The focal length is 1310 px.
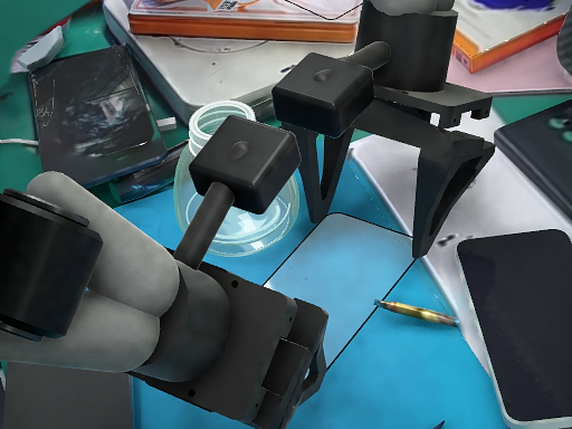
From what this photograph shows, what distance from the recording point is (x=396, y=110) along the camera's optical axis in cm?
74.9

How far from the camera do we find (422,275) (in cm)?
79.5

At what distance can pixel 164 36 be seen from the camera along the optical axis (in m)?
0.993

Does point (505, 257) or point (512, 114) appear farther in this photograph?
point (512, 114)

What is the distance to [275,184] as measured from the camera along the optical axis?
0.647 meters

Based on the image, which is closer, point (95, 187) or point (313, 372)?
point (313, 372)

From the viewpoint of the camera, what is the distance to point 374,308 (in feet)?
2.503

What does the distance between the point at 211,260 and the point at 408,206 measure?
0.132m

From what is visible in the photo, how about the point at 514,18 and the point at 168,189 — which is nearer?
the point at 168,189

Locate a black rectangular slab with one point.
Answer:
(95,144)

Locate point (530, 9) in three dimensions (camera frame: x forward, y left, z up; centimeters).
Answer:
(97.0, -18.2, 15.2)

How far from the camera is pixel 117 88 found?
0.959 m

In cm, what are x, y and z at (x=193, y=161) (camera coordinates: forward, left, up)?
(65.0, 4.6, 2.6)

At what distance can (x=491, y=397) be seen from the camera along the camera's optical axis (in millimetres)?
716

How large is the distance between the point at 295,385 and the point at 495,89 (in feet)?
1.187

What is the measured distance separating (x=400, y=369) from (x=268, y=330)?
0.136 metres

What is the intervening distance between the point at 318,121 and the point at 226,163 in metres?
0.070

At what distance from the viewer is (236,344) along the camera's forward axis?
2.081ft
